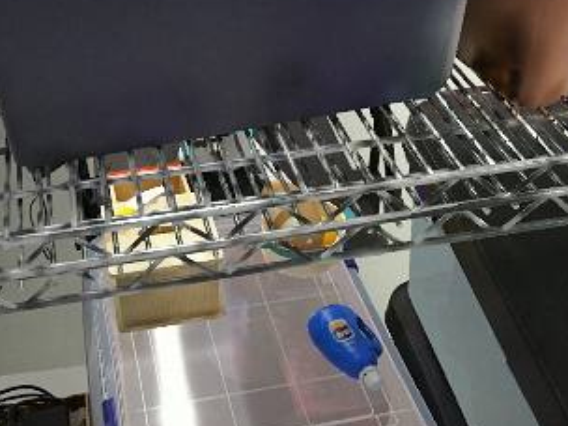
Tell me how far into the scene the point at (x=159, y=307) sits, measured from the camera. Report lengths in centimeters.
106.7 cm
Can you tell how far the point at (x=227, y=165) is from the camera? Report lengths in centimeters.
51.1 cm
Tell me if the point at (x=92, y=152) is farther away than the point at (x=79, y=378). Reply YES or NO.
NO
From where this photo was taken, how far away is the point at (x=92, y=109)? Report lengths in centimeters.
49.4 cm
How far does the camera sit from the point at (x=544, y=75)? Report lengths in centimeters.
54.7 cm
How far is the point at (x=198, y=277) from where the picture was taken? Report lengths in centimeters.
50.0 cm
